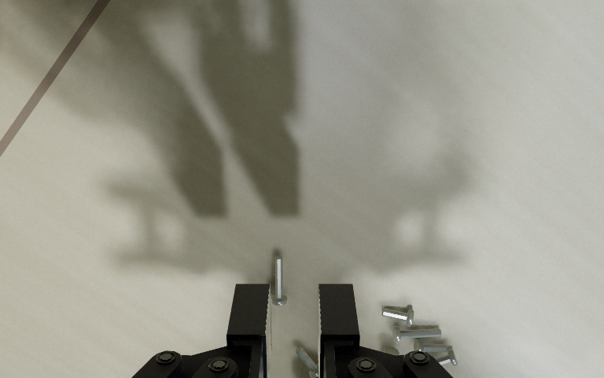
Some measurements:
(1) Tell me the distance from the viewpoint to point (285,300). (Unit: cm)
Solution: 17.0
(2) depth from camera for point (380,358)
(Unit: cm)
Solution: 12.6
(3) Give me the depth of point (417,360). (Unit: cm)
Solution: 12.0
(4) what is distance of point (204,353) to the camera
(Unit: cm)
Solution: 12.8
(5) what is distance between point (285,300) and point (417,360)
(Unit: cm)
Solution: 5.6
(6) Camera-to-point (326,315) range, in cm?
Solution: 13.4
